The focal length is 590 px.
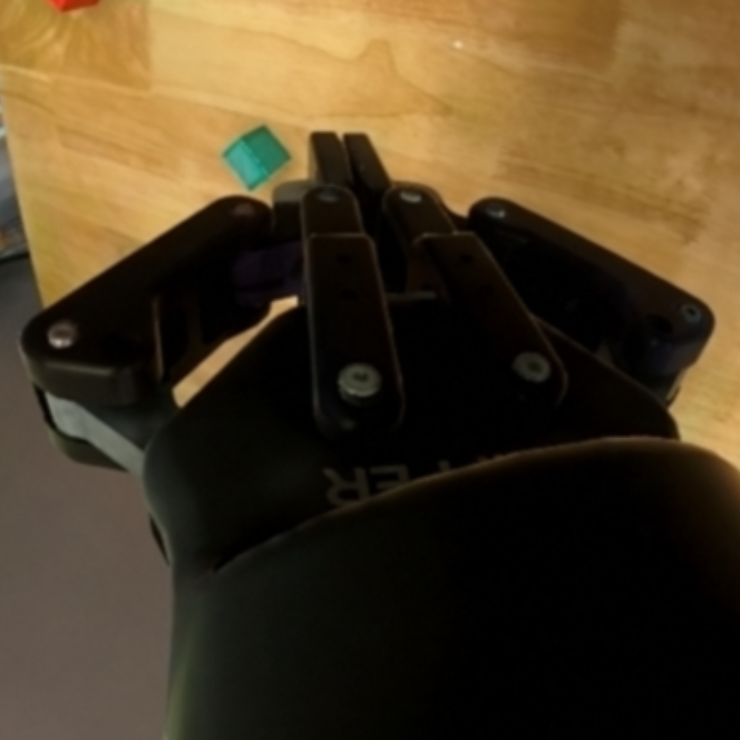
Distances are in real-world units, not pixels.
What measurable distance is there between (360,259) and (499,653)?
0.238 ft

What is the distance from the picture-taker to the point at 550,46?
0.28 metres

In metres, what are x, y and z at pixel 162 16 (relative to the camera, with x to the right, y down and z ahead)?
(-0.143, -0.252, 0.350)

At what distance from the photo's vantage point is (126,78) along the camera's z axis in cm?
39.8

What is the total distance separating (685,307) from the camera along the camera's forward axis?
105 mm

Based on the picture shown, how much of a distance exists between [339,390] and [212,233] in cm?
4.7

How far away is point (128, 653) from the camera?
47.0 cm

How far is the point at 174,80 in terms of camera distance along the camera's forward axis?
0.38 m

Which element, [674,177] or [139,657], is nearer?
[674,177]

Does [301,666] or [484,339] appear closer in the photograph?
[301,666]

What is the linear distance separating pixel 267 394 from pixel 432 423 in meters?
0.02

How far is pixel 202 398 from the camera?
0.08m

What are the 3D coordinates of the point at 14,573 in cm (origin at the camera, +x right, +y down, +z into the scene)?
(-33.2, 21.8, 48.8)

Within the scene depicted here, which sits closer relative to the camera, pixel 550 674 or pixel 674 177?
pixel 550 674

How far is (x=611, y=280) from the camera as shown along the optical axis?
0.11 m

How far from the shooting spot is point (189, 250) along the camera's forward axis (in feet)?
0.33
